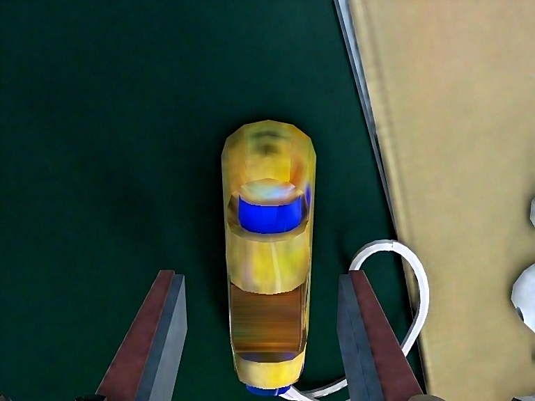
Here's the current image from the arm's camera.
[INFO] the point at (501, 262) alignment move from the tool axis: right: 0.079 m, then up: 0.004 m
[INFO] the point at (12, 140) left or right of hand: left
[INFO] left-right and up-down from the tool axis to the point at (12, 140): left: 0.077 m, then up: 0.044 m
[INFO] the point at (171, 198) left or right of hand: left
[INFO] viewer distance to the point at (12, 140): 0.186 m
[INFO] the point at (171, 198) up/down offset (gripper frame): up: 0.024 m
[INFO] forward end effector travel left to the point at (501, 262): 0.018 m
